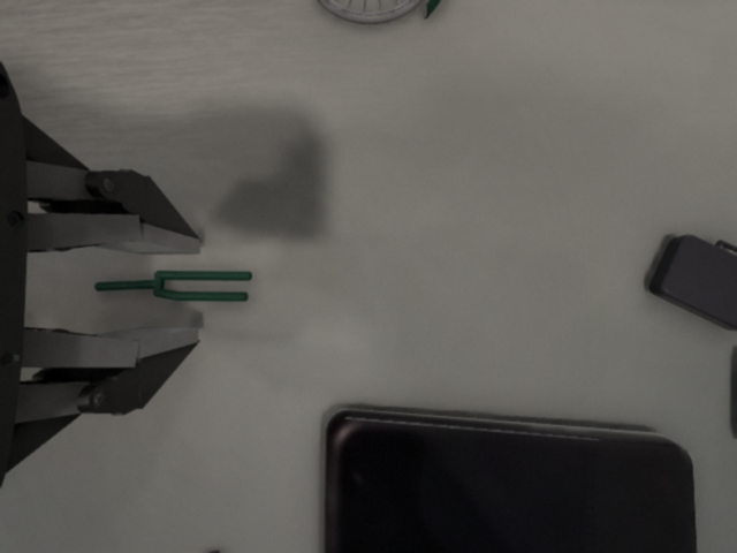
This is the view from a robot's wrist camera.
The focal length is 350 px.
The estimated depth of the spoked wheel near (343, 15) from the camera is 17.0 cm.
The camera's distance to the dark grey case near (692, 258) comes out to 15.4 cm.
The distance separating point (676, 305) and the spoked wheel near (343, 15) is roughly 20.9 cm.
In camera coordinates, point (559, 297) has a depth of 16.5 cm.
